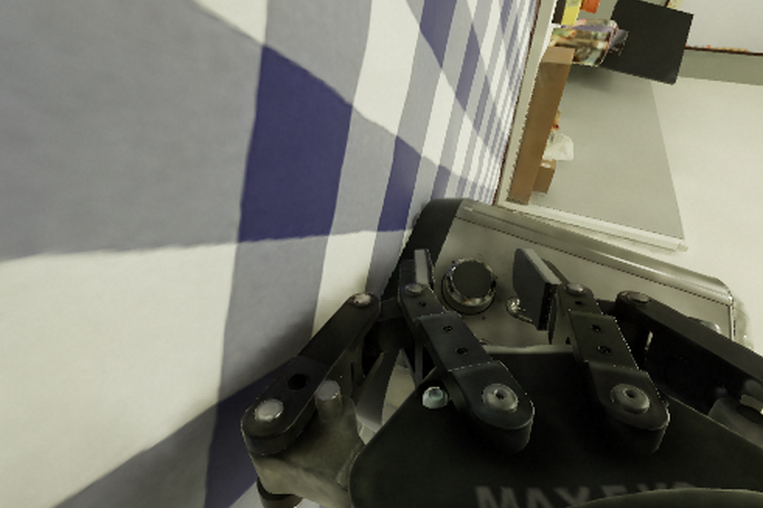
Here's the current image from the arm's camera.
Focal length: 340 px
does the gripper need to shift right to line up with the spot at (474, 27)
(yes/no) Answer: yes
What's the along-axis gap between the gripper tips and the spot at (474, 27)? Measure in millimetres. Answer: about 100 millimetres
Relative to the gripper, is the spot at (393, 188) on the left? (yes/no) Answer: yes
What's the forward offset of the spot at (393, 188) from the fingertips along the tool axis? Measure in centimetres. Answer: about 0.5 centimetres
